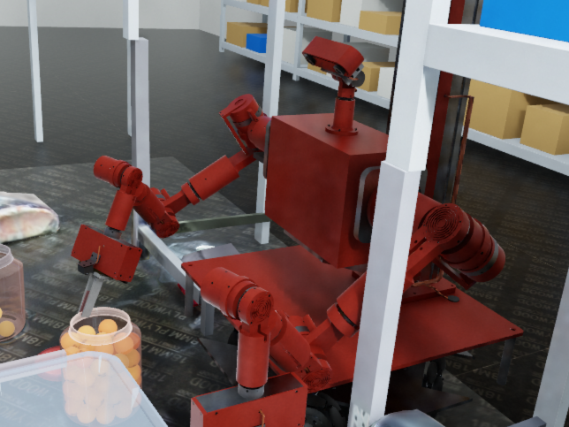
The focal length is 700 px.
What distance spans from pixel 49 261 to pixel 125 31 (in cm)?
75.8

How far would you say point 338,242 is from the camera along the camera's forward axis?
1318 millimetres

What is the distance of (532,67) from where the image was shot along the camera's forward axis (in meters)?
0.760

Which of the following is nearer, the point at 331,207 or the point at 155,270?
the point at 331,207

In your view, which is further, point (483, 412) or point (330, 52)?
point (483, 412)

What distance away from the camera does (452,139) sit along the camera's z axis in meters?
1.531

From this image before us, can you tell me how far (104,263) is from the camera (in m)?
1.472

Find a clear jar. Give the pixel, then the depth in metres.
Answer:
[1, 305], 1.727 metres

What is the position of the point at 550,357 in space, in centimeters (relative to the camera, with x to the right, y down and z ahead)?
(52.8, 28.6, 138.4)

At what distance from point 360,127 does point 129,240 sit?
120.7 centimetres

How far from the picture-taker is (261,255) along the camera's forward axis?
1742 millimetres

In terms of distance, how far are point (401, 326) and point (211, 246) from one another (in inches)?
40.88

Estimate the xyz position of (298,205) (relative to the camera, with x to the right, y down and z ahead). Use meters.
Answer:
(0.028, -0.016, 1.438)

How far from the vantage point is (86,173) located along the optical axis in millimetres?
3050

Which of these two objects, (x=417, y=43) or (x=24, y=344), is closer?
(x=417, y=43)

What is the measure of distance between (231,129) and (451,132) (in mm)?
535

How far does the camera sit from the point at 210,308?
6.029 ft

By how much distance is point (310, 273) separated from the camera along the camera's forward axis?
1.668 metres
